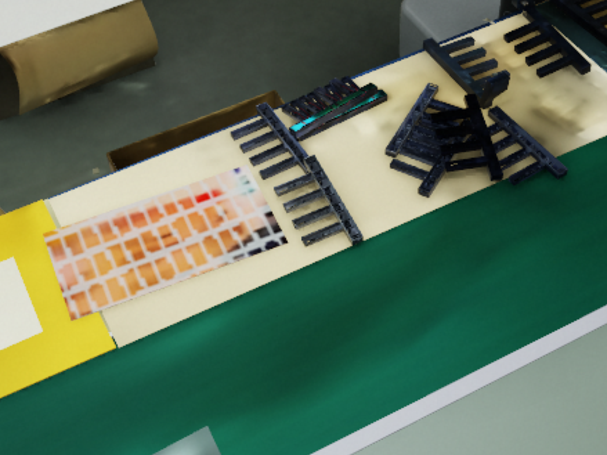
Tell me which of the dark comb-shaped rack at pixel (284, 136) and the spot at (538, 381) is more distant from the lens. Tell me briefly.
The dark comb-shaped rack at pixel (284, 136) is further away.

Which is the more distant of the spot at (432, 46) and the spot at (360, 271)? Tell me briefly.
The spot at (432, 46).

Order the spot at (331, 21) and the spot at (503, 68) by distance to the camera: which is closest? Tell me briefly.
Pretty sure it's the spot at (503, 68).

Can you estimate how far the dark comb-shaped rack at pixel (284, 136) is from the spot at (602, 176)? Roughly is fine. Tell me briefly.
About 0.6 m.

Estimate the real-world distance between the spot at (398, 267) and the spot at (432, 46). Roughly is fine. Tell me briefly.
Straight line: 0.6 m.

